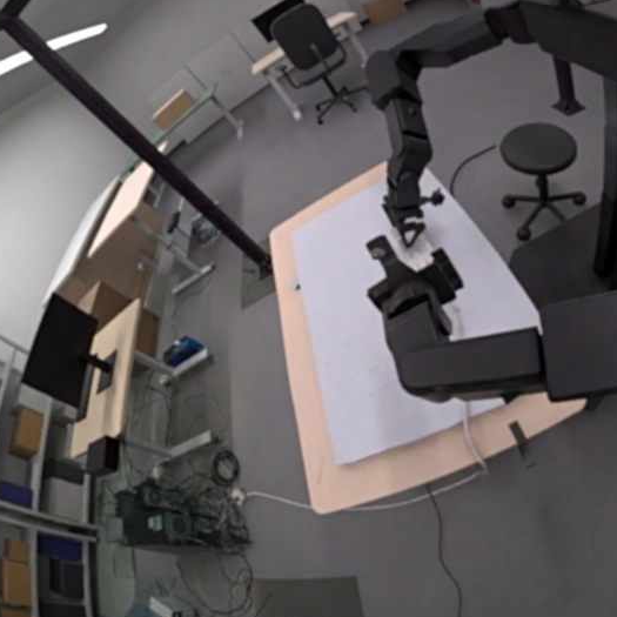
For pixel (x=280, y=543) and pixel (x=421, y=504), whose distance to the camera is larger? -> It would be pixel (x=280, y=543).
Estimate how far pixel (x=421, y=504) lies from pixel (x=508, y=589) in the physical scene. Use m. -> About 0.46 m.
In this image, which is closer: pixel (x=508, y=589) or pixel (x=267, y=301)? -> Closer: pixel (x=508, y=589)
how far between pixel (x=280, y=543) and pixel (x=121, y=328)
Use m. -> The distance is about 1.38 m.
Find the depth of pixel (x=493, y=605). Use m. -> 0.73 m.
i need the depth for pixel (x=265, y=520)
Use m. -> Its depth is about 1.35 m.
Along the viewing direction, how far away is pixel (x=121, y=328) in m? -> Close to 1.77 m.
